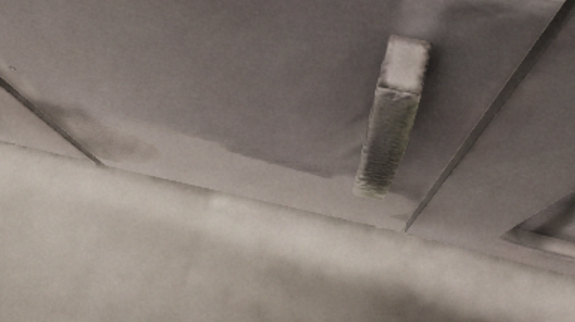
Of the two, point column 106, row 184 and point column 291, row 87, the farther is point column 106, row 184.
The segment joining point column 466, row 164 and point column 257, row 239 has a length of 0.243 meters.
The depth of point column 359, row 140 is 0.251 meters.
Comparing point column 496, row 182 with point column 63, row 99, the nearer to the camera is point column 496, row 182.
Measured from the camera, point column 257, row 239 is 0.457 meters away.
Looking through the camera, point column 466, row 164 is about 0.246 meters away.
